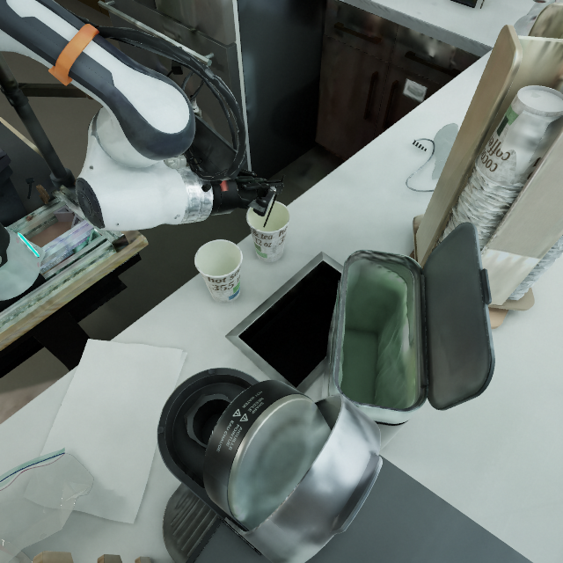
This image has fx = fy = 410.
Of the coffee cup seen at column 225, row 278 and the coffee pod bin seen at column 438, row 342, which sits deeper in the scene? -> the coffee cup
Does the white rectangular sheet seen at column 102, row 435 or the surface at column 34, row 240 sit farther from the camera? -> the surface at column 34, row 240
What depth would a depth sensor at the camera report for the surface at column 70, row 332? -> around 1073mm
